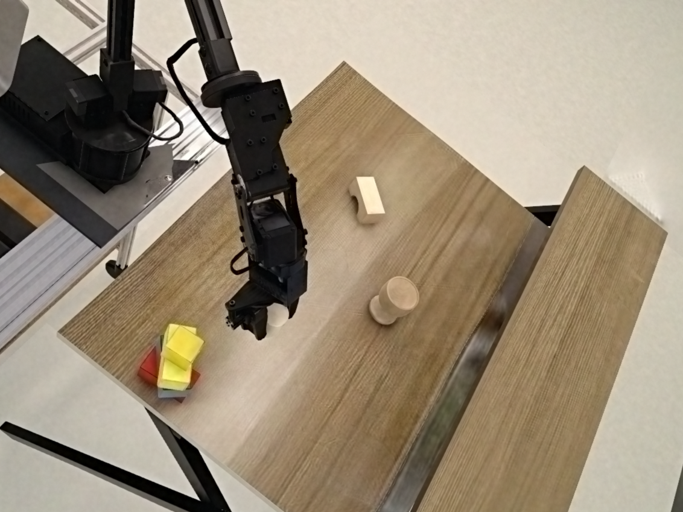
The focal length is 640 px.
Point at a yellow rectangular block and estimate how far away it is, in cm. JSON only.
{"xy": [175, 374], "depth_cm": 64.0}
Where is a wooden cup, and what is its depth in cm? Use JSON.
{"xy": [393, 298], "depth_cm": 84.9}
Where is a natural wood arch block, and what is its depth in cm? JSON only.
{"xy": [374, 205], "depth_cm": 90.3}
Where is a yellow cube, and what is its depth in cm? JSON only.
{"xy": [177, 347], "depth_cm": 62.3}
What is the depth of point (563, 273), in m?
0.83
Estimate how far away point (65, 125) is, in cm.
74.6
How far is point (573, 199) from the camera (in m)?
0.90
